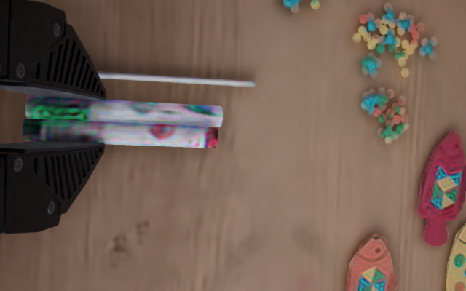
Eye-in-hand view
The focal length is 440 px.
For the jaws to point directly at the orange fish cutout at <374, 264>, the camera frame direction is down.
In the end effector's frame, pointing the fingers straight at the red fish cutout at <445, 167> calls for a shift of 8.1 inches right and 1.2 inches down.
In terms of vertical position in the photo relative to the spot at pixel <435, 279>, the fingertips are further up.
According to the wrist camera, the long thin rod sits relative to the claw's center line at 0.9 inches up.
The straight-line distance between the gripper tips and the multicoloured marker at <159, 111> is 1.5 inches.
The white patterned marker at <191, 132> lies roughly 2.1 inches from the fingertips.
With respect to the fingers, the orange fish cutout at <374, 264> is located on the right.
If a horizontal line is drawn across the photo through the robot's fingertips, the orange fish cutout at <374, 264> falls below it.
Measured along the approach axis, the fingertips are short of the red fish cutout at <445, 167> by 4.0 inches.
